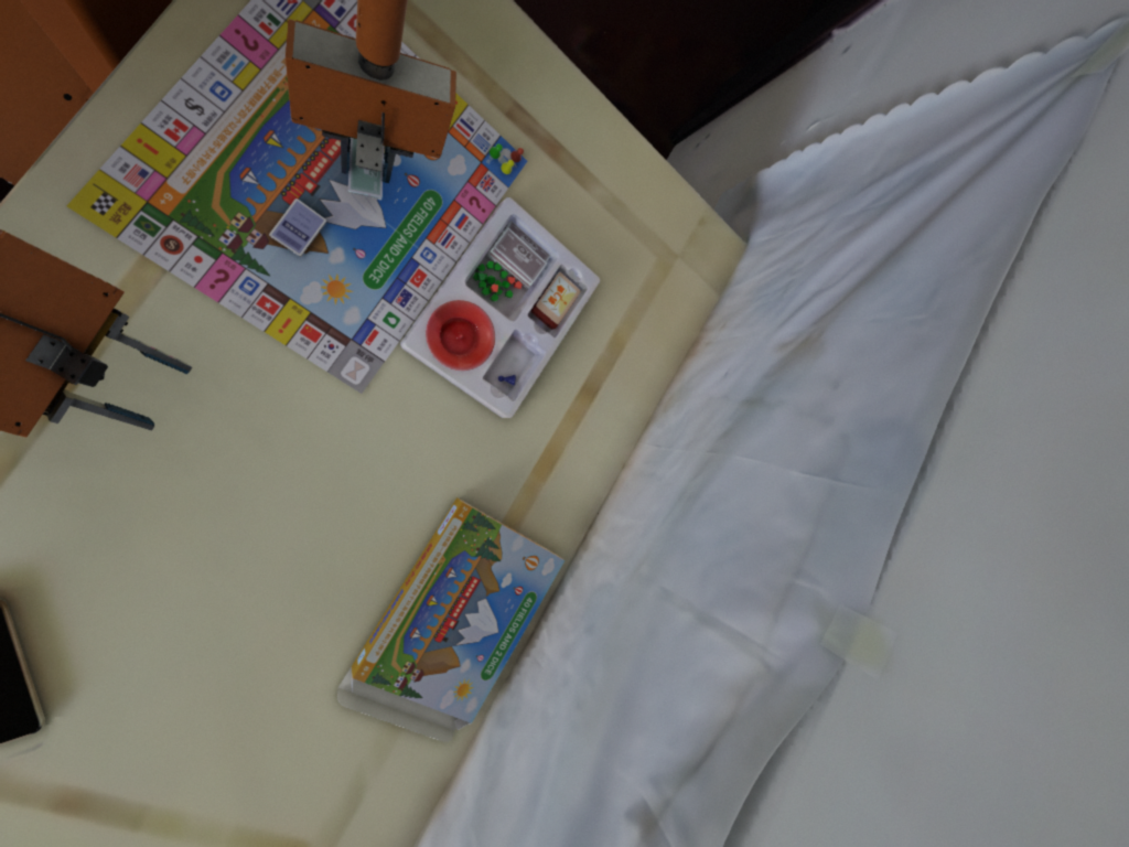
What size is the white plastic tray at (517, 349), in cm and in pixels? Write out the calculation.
Actual size ≈ 27.8 cm
Edge pixels: (453, 383), (556, 238)
Apparent size = √((556 − 453)² + (383 − 238)²) = 178 px
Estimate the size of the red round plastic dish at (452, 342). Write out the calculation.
Actual size ≈ 10.2 cm
Edge pixels: (460, 299), (460, 370)
Apparent size = 370 − 299 = 71 px
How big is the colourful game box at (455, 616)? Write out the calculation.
Actual size ≈ 33.6 cm
Edge pixels: (394, 724), (508, 526)
Apparent size = √((508 − 394)² + (724 − 526)²) = 228 px
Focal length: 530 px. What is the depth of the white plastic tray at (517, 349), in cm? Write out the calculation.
Distance = focal length × actual size / apparent size = 530 × 27.8 / 178 = 82.8 cm
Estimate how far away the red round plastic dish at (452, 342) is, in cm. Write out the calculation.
Distance = focal length × actual size / apparent size = 530 × 10.2 / 71 = 76.1 cm
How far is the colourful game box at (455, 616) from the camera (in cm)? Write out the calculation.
Distance = focal length × actual size / apparent size = 530 × 33.6 / 228 = 78.1 cm
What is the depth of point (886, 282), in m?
0.67
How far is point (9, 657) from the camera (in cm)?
60.2
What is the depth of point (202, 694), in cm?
69.3
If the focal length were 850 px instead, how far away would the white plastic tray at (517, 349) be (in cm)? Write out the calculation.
Distance = focal length × actual size / apparent size = 850 × 27.8 / 178 = 132.8 cm
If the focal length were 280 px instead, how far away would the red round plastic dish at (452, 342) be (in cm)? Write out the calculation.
Distance = focal length × actual size / apparent size = 280 × 10.2 / 71 = 40.2 cm
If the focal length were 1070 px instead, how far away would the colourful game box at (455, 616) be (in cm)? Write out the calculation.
Distance = focal length × actual size / apparent size = 1070 × 33.6 / 228 = 157.7 cm
